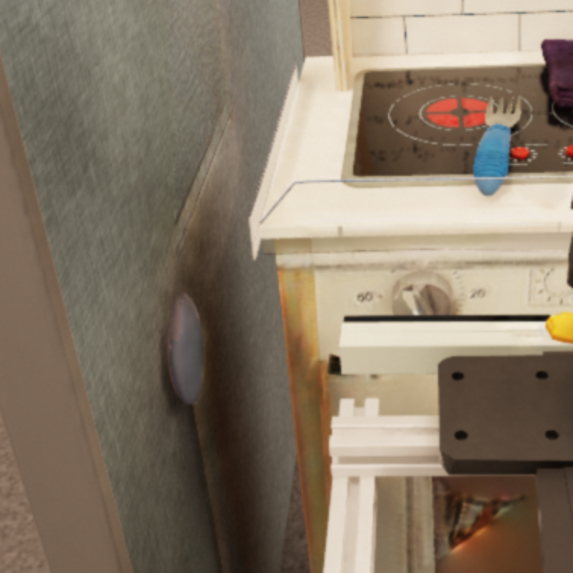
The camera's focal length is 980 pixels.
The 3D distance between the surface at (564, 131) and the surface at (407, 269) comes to 6 inches.
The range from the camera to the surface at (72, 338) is 21 inches.
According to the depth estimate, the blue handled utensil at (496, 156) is 25 inches from the camera.
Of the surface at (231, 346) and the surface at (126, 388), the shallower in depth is the surface at (126, 388).
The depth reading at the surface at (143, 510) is 26 inches.
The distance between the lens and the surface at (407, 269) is 25 inches.
